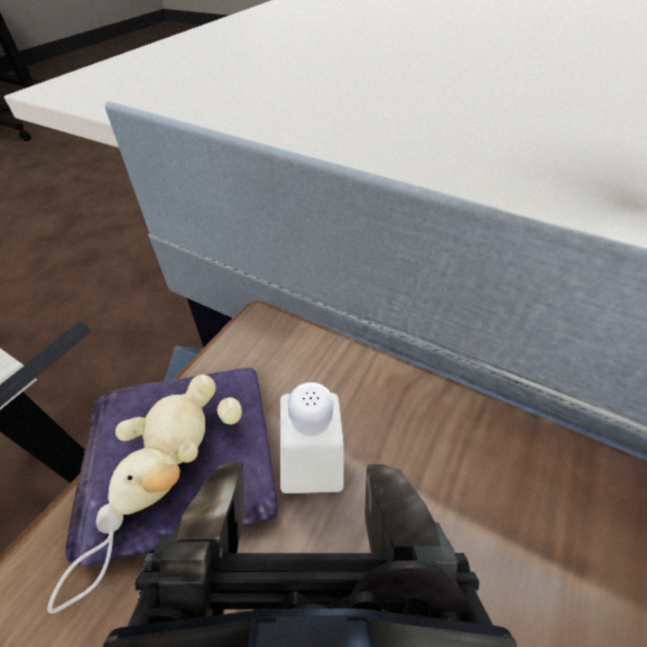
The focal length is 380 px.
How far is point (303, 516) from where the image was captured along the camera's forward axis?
8.28 inches

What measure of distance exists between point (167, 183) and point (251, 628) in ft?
0.94

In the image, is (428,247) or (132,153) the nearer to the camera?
(428,247)

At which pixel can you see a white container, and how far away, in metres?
(298,421), 0.170 metres

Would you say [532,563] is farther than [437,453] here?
No

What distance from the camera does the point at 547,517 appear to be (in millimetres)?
217

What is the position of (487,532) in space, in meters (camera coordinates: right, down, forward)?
(0.086, 0.110, 0.210)

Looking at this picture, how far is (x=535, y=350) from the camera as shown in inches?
9.26

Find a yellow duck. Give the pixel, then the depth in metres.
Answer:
(151, 472), 0.181 metres

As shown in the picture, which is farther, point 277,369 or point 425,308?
point 277,369

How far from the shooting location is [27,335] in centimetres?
113.8

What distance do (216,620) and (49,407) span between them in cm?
115.0

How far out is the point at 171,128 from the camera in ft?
0.82

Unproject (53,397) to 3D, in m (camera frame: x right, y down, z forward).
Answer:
(-0.744, 0.203, 1.001)

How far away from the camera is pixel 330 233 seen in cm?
24.7

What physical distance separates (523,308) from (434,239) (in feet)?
0.20

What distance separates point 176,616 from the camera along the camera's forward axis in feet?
0.33

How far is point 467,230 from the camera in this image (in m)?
0.20

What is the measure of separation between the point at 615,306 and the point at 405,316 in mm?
109
